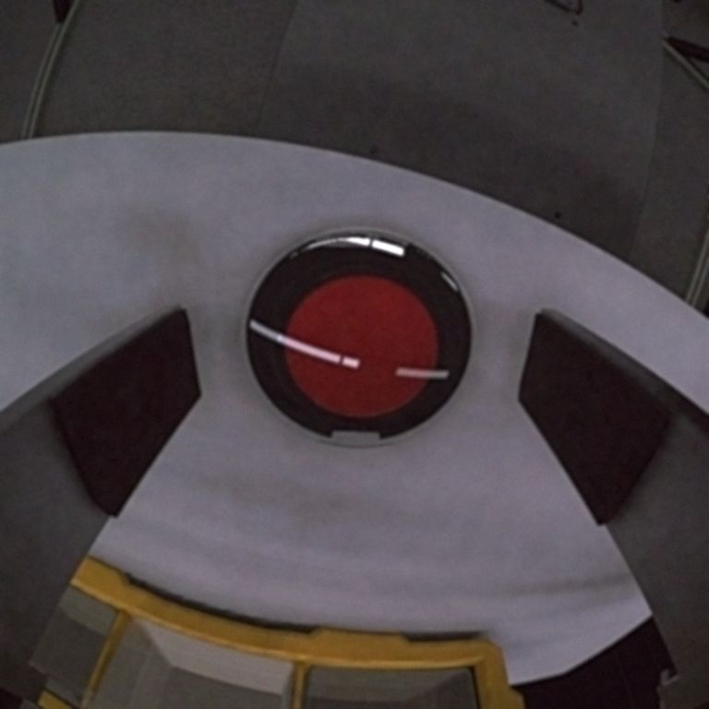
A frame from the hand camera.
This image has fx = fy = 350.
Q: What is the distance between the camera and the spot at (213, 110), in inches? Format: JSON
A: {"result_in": 22.9}
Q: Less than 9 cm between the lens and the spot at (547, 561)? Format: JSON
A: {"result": false}
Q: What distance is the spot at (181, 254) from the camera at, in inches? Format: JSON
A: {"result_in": 3.4}
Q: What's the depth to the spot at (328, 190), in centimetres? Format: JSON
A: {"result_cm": 7.9}
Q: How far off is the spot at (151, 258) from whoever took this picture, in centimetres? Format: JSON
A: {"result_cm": 8.6}
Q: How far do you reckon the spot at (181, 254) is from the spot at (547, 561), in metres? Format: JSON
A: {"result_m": 0.215}
